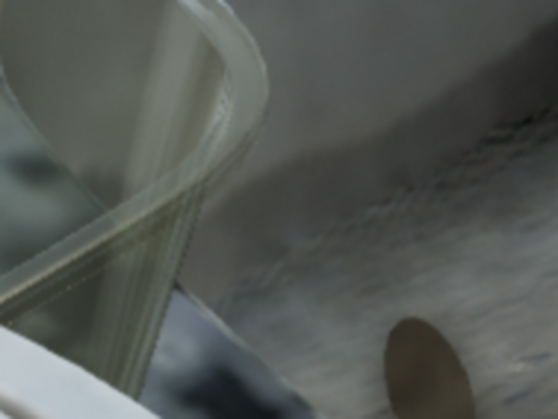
**Quick one: depth of the surface at (x=550, y=178)?**
76.7 cm.

**If I'm looking through this camera, how far away is the surface at (x=261, y=193)?**
71.5 cm.

**100 cm: is the surface at (x=506, y=19) farther than that from the camera? Answer yes or no.**
No.

**Say the depth of the surface at (x=544, y=216).**
76.1 cm.

**Estimate the distance that separates the surface at (x=473, y=25) and the surface at (x=261, y=193).**
7.3 cm.

**How far is the surface at (x=544, y=107) from me, looking through this camera?**
76.7 cm.

